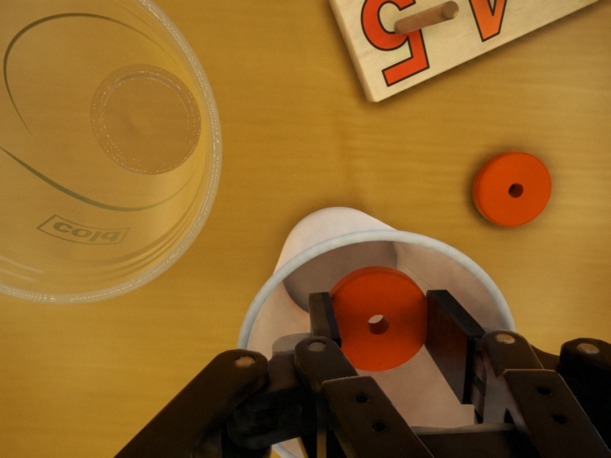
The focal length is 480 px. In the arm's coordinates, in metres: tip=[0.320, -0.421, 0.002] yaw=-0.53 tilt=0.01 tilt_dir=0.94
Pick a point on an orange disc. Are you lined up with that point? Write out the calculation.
Orange disc: at (531, 181)
Where the gripper would land: (346, 251)
Offset right in the image: about 0.093 m
Offset up in the image: about 0.034 m
Image right, in the arm's axes = (cos(yaw), sin(yaw)) = (cos(-0.53), sin(-0.53)) = (0.863, -0.506)
Image up, in the arm's axes = (-sin(yaw), cos(yaw)) = (0.506, 0.863)
Move = offset right * image right + offset up * image up = 0.093 * (0.863, -0.506) + 0.034 * (0.506, 0.863) = (0.097, -0.018) m
Target = tip + move = (0.320, -0.421) + (0.097, -0.018) = (0.417, -0.439) m
Distance to move = sqrt(0.097^2 + (-0.018)^2) = 0.099 m
Lined up (within 0.02 m)? 0.099 >= 0.02, so no
